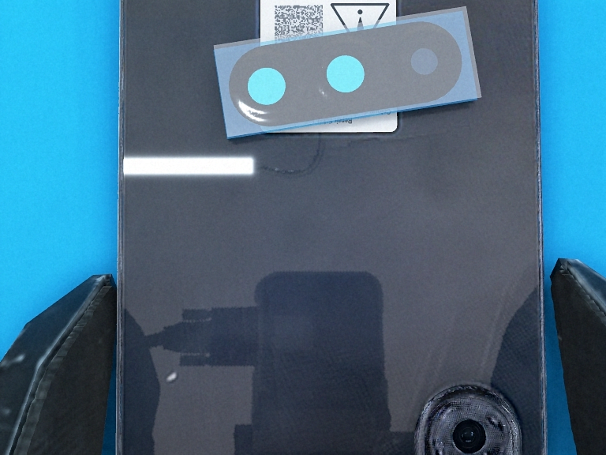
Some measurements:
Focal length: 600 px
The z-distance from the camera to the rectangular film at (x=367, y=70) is 0.104 meters.
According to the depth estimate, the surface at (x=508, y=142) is 0.108 meters from the camera.
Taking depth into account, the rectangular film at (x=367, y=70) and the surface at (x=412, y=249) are 0.032 meters apart.
